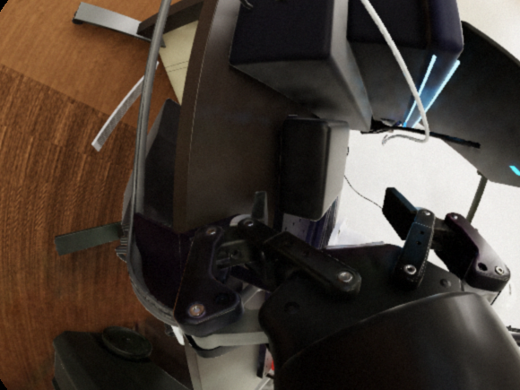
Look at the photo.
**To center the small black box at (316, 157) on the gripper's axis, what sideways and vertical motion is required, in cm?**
0.1 cm right, then 1.4 cm up

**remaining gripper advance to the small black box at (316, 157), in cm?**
4.7 cm

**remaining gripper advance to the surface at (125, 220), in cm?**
6.8 cm

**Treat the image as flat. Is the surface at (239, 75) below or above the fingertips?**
above

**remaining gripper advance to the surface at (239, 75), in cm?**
4.0 cm

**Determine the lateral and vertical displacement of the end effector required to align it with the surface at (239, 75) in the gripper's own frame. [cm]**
6.5 cm left, then 8.7 cm up

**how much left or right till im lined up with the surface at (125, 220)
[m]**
0.240 m left

